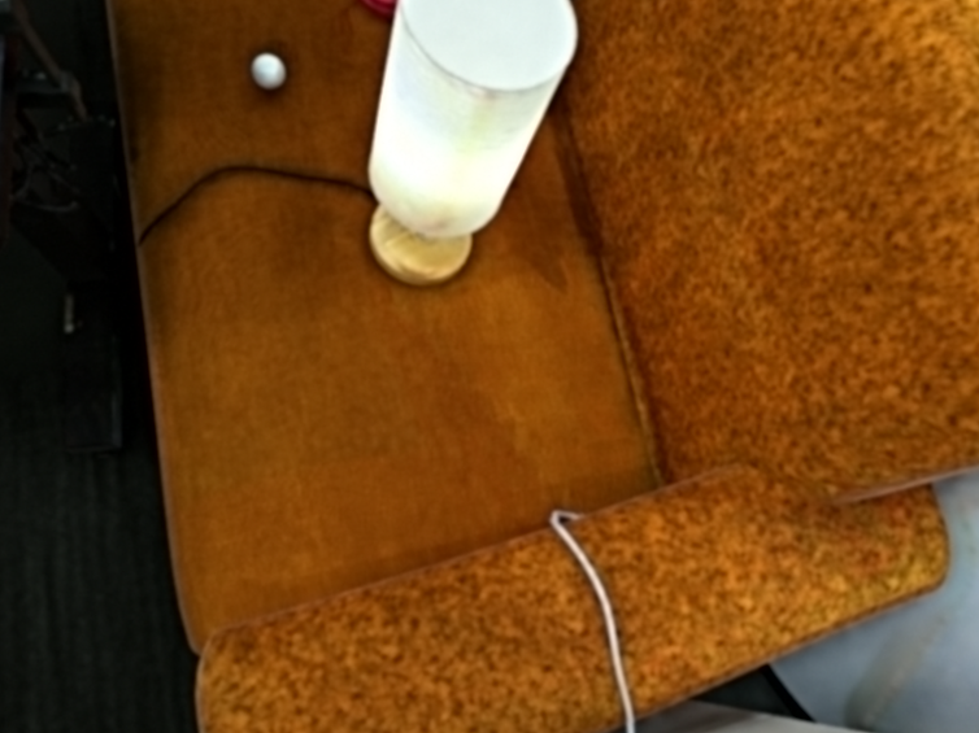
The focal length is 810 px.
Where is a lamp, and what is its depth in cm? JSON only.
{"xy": [470, 40], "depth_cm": 76.4}
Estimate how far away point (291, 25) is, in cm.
102.6
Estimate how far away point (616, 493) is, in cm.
98.1
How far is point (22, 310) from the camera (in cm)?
130.9
